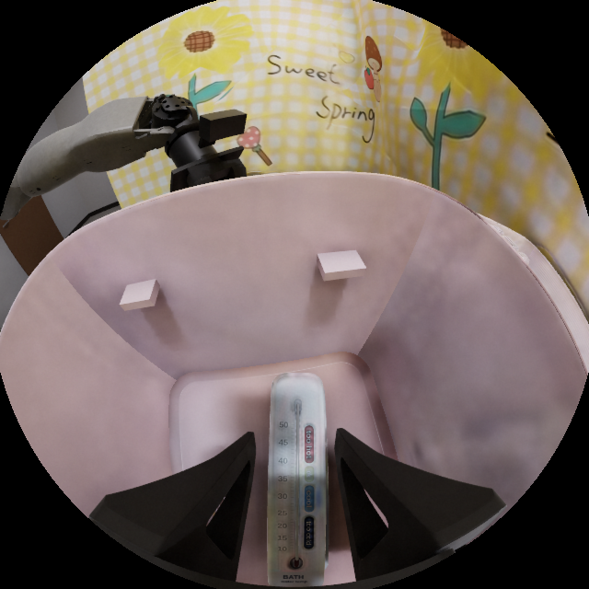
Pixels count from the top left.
How far is the white thermometer at (x=299, y=524) from where the picture was taken in centimeters? Leave out the unit.
5.9

How far off is the white thermometer at (x=299, y=524) from the point at (x=155, y=426) in centimeters? Leave out the unit.
10.2

The point at (x=312, y=315) is how far from the camera in centimeters? Leave out the unit.
10.7

how much deeper in the frame is the point at (x=155, y=426) than the point at (x=65, y=275)
Use centimeters. Leave out the unit.
4.7

